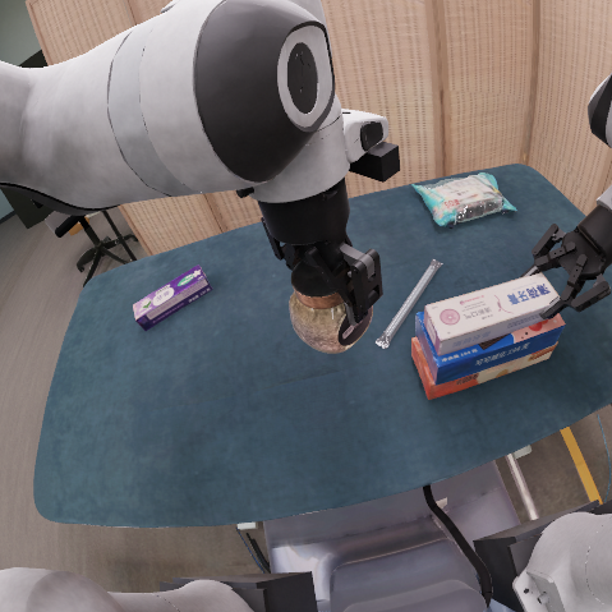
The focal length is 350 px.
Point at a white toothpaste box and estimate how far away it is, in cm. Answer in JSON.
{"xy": [464, 325], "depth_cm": 43.2}
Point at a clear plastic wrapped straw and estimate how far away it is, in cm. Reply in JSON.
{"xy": [405, 309], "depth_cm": 62.6}
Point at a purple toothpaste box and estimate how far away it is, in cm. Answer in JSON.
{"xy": [169, 306], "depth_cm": 69.7}
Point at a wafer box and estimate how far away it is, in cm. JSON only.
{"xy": [429, 383], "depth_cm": 48.1}
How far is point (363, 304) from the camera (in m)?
0.313
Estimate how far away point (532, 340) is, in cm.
45.3
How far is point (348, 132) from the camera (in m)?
0.239
